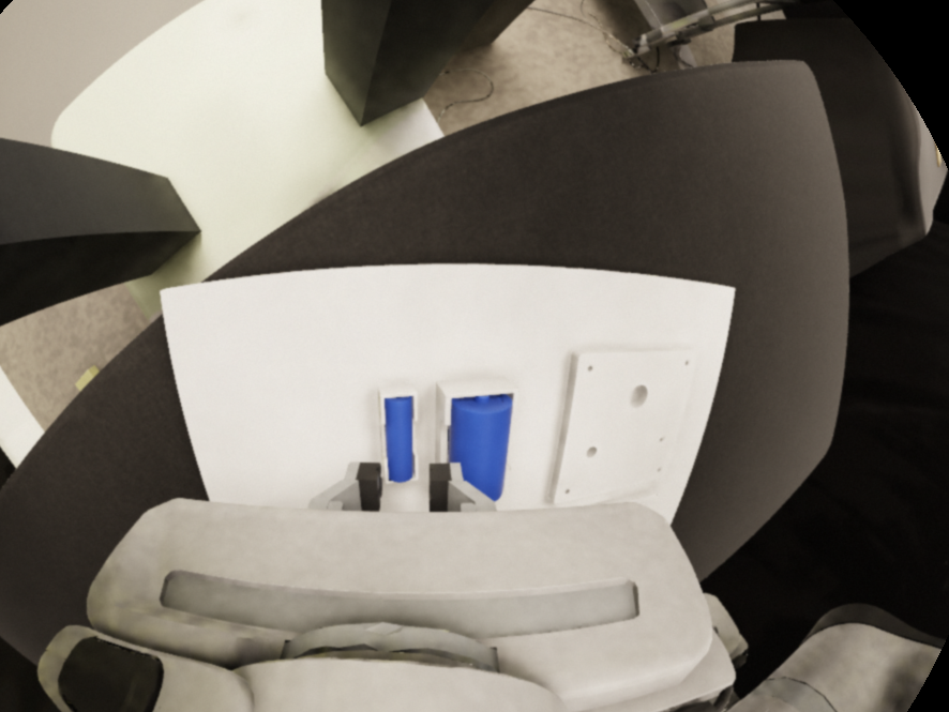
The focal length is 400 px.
Operator: pointing at the surface at <737, 154>: required horizontal and vertical move
I need it in centimeters. A rough figure will do. Positive means left and up.
Robot: -25, 20
Operator: What's the approach-axis offset to the surface at <408, 372> from the fingertips? I need it in centimeters. A rough figure will do.
Robot: 4
Operator: if the hand moves 20 cm straight ahead, does it still fall short of the surface at <737, 154>
Robot: No
